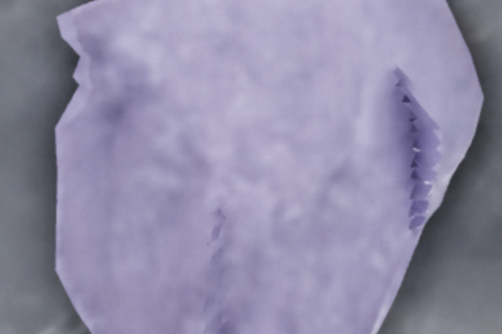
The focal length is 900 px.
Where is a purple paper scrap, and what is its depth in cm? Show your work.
Pixel: (256, 106)
Edge pixels: (57, 184), (448, 184)
Size in pixels = 448 - 57 = 391 px
Actual size ≈ 4.6 cm
Depth = focal length * actual size / size in pixels = 900 * 4.6 / 391 = 10.6 cm
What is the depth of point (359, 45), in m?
0.098
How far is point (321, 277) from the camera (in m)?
0.101
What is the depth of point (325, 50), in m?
0.098
